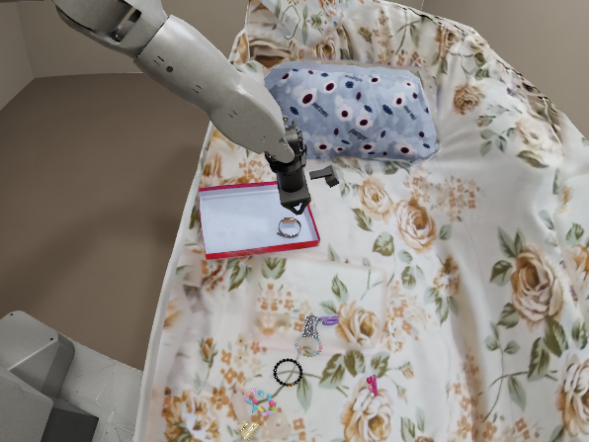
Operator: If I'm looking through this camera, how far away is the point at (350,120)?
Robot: Its depth is about 92.2 cm.
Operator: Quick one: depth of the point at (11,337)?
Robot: I'd estimate 56.3 cm.
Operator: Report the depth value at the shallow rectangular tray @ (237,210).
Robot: Roughly 84.4 cm from the viewpoint.
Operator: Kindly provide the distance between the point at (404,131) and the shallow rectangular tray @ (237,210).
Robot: Somewhere around 58.1 cm.
